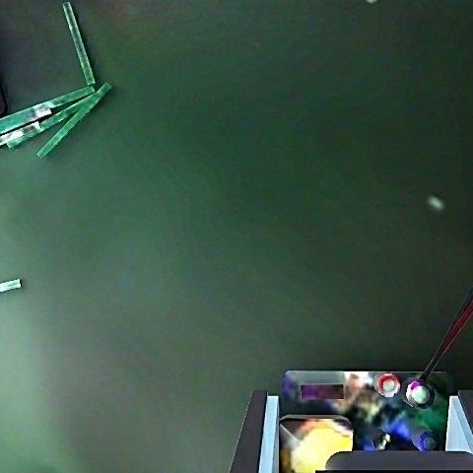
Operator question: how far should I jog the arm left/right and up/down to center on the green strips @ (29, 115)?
4.6 in to the left, then 2.9 in up

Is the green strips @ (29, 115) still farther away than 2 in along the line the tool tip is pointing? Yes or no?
yes

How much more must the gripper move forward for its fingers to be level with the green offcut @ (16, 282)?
2.3 in

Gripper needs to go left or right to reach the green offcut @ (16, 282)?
left

